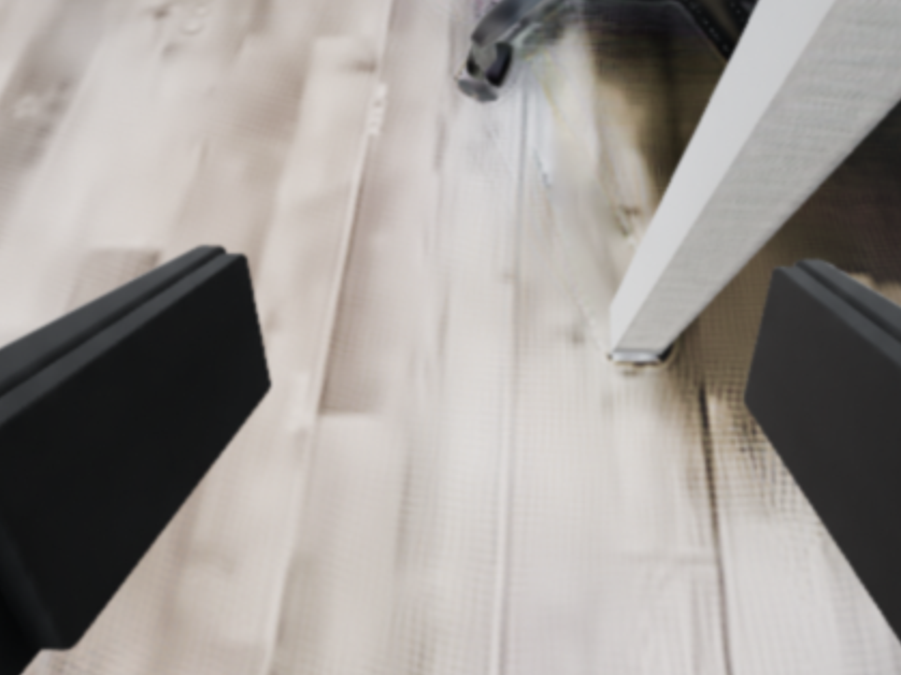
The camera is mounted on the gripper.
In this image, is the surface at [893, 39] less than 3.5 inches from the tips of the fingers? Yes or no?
no
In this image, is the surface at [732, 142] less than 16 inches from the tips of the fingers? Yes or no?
yes
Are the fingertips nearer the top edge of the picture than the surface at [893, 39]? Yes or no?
no
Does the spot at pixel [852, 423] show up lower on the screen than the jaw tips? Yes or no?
yes
